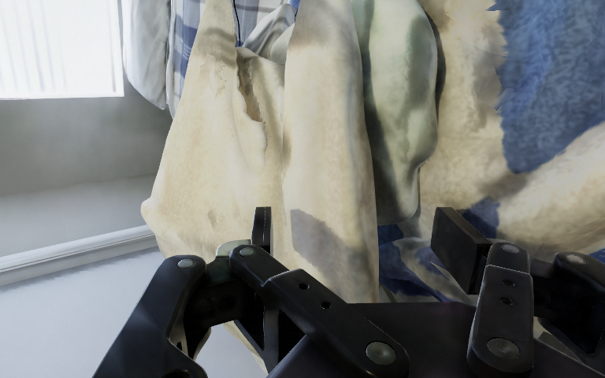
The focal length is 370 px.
Looking at this frame, how far are the fingertips from the surface at [299, 38]? Reply in plain English.
=> roughly 3.3in
Looking at this frame, how far are the fingertips from the surface at [380, 160]? Reply in plain English.
=> roughly 1.3in
Looking at this frame, how far are the fingertips from the surface at [506, 70]? Reply in plain English.
=> roughly 4.1in
